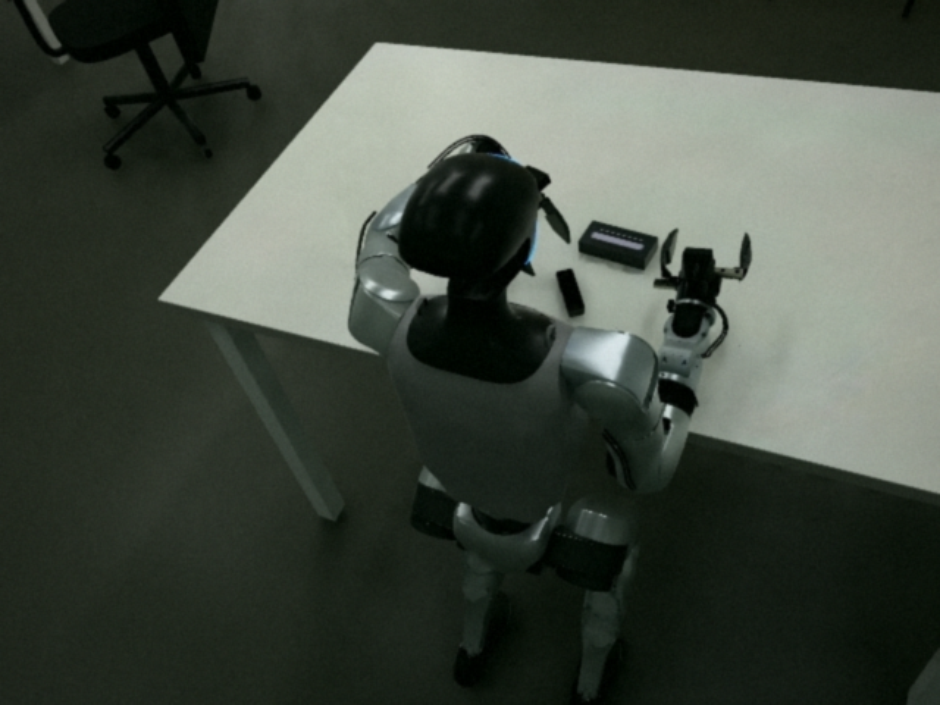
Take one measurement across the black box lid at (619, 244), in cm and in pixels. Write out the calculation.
Physical size ≈ 11.5 cm
Opposite edges: (582, 235), (653, 254)
Size in pixels = √((653 - 582)² + (254 - 235)²) = 73 px
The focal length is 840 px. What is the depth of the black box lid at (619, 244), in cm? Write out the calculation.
Depth = focal length × physical size / size in pixels = 840 × 11.5 / 73 = 132.3 cm
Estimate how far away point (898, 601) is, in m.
1.667
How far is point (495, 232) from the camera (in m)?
0.720
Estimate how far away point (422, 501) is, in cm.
122.9
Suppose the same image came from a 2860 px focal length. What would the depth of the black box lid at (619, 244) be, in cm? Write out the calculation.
Depth = focal length × physical size / size in pixels = 2860 × 11.5 / 73 = 450.5 cm
